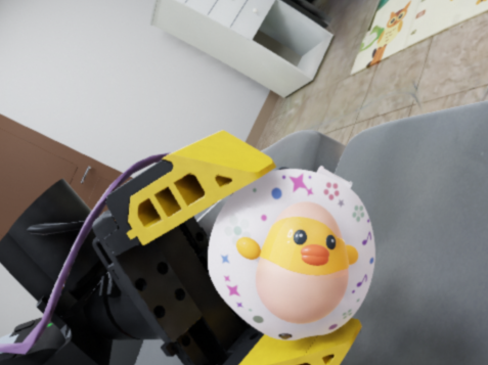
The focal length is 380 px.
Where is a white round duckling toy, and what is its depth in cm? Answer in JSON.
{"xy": [258, 253], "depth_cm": 13.5}
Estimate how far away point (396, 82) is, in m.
1.344
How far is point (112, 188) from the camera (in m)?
0.219
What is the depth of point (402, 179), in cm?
38.7
